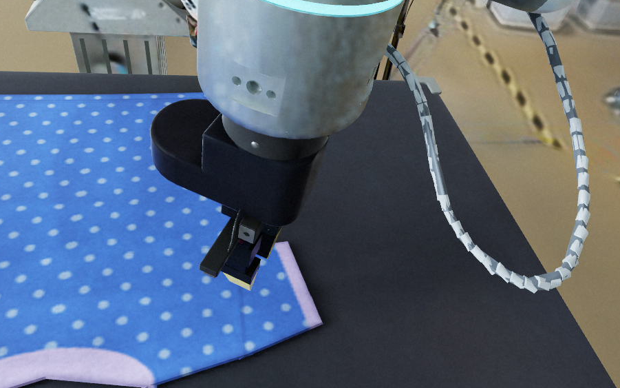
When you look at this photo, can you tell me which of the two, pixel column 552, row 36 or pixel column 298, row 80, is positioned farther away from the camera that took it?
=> pixel column 552, row 36
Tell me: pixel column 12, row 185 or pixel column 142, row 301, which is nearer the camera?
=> pixel column 142, row 301
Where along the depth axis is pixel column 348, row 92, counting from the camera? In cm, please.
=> 23.9 centimeters
